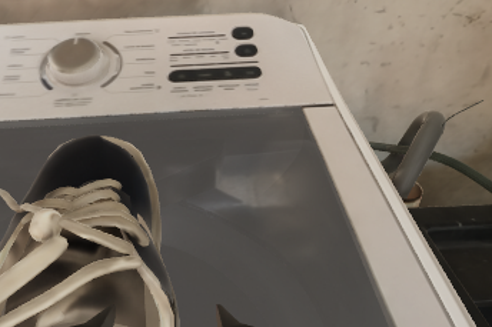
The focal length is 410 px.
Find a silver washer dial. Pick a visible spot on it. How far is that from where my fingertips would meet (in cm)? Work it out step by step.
Where the fingertips would meet: at (166, 309), depth ≈ 19.2 cm
Silver washer dial: at (86, 63), depth ≈ 44.5 cm
Forward = object depth − fingertip depth = 44.5 − 19.2 = 25.3 cm
Right of the fingertips ≈ -9.8 cm
Down from the fingertips ≈ -15.7 cm
Total distance = √(forward² + right² + down²) = √(25.3² + (-9.8)² + (-15.7)²) = 31.3 cm
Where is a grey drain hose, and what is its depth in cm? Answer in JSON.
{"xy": [405, 169], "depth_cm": 53.1}
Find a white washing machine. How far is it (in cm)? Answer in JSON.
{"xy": [0, 53], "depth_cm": 48.8}
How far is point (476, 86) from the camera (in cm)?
74.8
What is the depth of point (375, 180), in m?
0.34
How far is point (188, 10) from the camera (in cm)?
67.0
